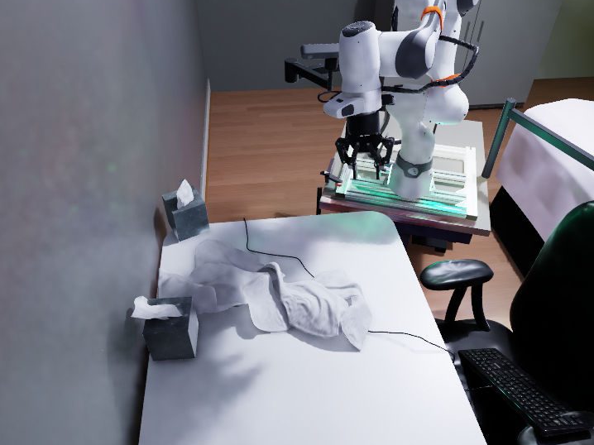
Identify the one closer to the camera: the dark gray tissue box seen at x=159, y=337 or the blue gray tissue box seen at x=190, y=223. The dark gray tissue box
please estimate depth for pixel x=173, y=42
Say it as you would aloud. Two hundred nineteen centimetres
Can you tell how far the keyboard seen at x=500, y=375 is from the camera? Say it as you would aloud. One hundred thirty-seven centimetres
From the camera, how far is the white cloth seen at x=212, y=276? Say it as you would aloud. One hundred thirty-nine centimetres
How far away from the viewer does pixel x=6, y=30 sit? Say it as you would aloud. Sixty-six centimetres
